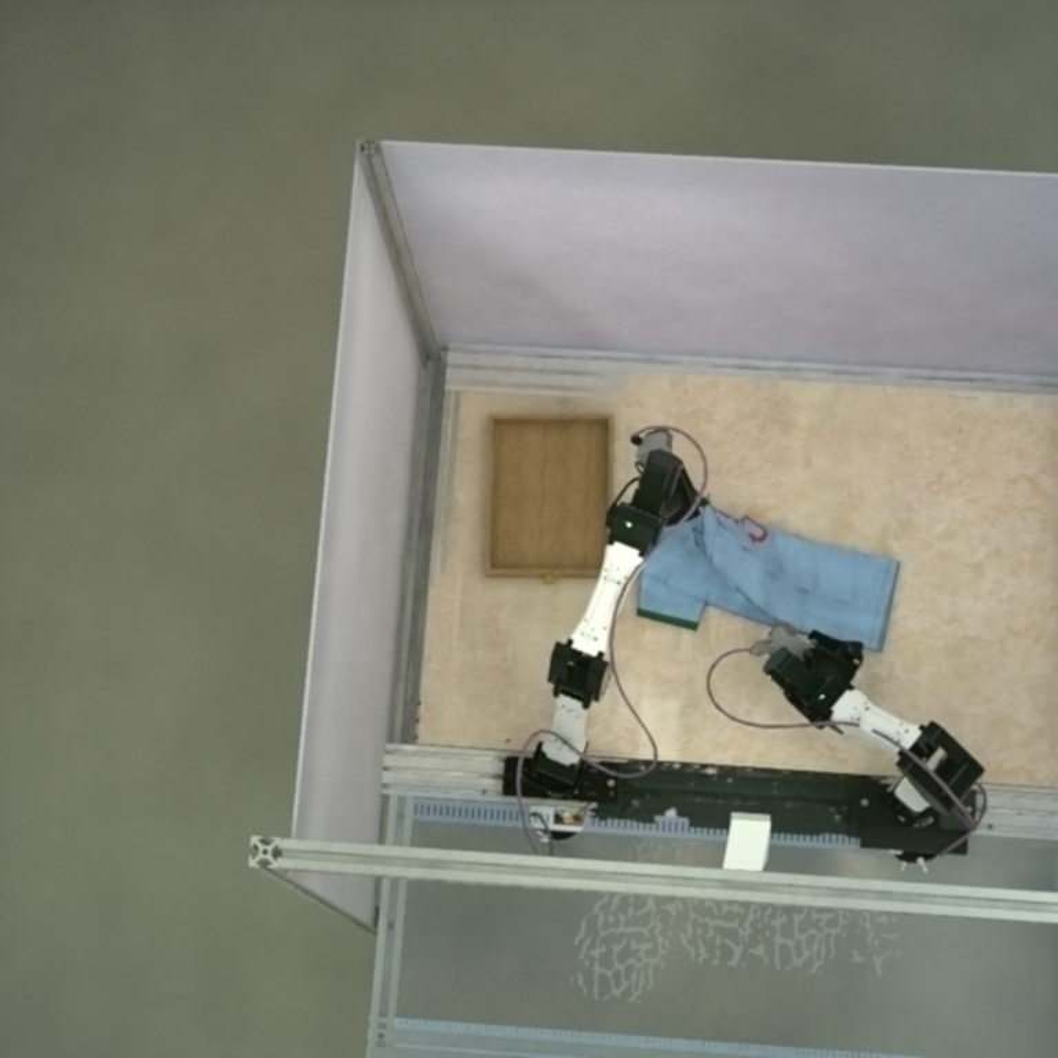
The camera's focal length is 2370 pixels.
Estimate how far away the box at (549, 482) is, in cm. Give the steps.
Real span ≈ 30.9 cm
Opposite edges: (547, 583), (551, 414)
Span in the image = sqrt((551 - 547)^2 + (583 - 414)^2) = 169 px
Depth = focal length * real span / span in the image = 2370 * 30.9 / 169 = 433.3 cm
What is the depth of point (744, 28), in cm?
526.9
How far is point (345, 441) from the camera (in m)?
3.443
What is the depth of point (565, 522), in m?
4.229
